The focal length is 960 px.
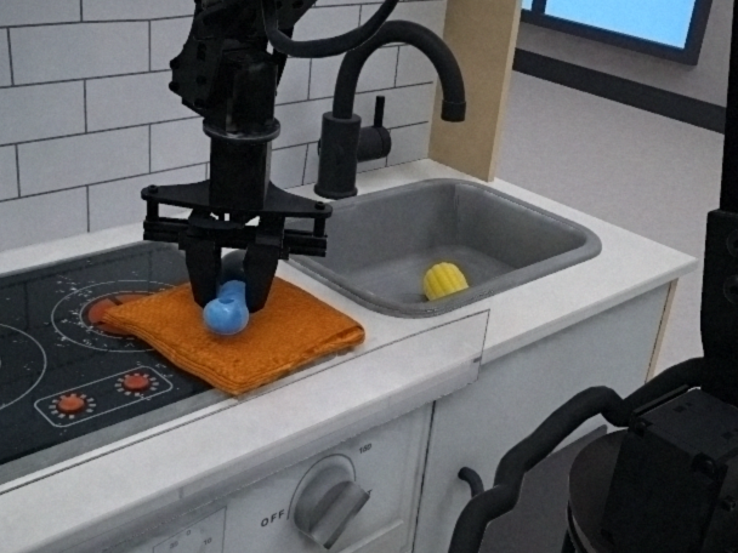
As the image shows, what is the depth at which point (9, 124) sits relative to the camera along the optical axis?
60.8cm

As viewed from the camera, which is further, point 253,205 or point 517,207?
point 517,207

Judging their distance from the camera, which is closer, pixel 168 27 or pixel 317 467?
pixel 317 467

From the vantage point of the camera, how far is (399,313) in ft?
1.984

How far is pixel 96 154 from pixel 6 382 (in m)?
0.218

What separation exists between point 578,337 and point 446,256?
207 mm

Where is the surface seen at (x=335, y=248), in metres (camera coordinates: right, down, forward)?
(-0.027, -0.023, 0.766)

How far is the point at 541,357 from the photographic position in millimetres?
645

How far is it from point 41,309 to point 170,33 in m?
0.220

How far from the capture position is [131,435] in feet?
1.531

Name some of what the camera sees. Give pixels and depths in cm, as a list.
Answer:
- stove knob (334, 514): 52.0 cm
- tap lever (380, 108): 79.1 cm

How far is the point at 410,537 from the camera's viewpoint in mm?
616

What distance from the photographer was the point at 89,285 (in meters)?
0.596

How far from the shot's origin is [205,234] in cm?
51.2

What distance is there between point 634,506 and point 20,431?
297mm

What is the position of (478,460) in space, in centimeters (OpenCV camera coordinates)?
(7.3, 12.2, 63.9)

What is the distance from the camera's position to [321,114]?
31.05 inches

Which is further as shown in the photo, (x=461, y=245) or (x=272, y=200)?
(x=461, y=245)
